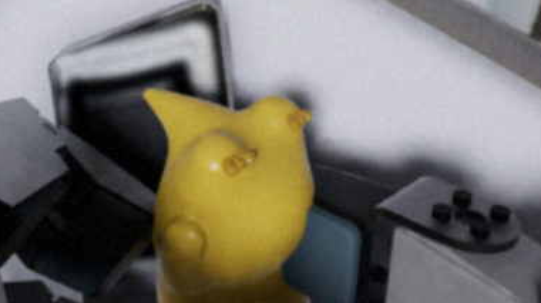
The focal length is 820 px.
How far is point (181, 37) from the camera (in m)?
0.214
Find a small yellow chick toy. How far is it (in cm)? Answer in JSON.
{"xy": [215, 214], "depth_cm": 16.9}
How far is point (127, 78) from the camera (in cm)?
21.9
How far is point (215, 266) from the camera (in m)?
0.174
